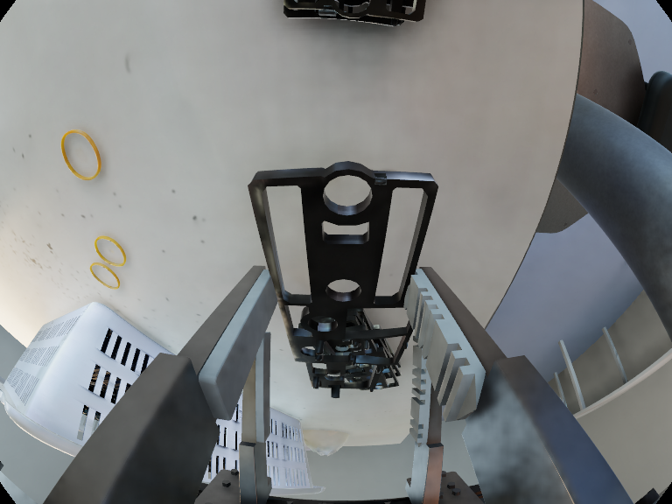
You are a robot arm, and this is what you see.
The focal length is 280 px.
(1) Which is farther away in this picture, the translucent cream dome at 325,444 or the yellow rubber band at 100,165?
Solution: translucent cream dome
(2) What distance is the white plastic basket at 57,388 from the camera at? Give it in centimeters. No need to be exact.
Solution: 12
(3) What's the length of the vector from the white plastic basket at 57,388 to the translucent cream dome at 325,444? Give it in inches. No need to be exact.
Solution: 22
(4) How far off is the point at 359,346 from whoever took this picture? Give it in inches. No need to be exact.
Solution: 7
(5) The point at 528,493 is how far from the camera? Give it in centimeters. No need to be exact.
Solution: 2
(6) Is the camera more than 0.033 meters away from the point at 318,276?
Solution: Yes.
